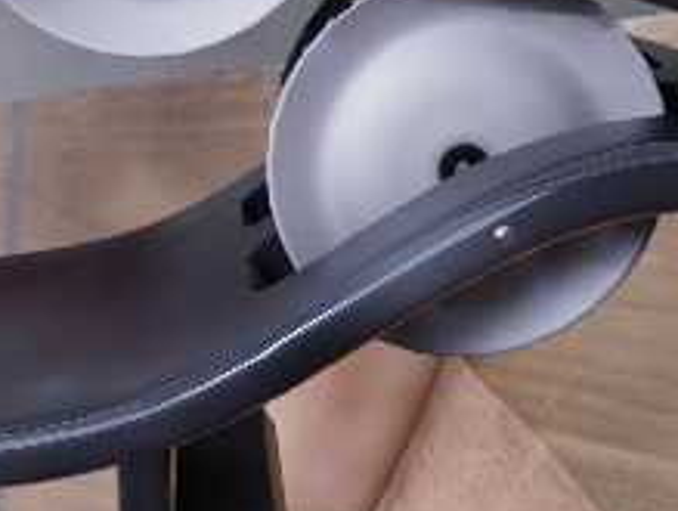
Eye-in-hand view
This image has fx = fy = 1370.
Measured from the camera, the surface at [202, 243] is 5.6 in away.
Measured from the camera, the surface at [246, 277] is 5.0 in away.
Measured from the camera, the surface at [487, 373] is 15.5 in away.
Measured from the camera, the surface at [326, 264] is 4.6 in away.
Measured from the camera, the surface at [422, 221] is 4.5 in away.
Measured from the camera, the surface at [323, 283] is 4.5 in away.
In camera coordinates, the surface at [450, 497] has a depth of 15.7 in.
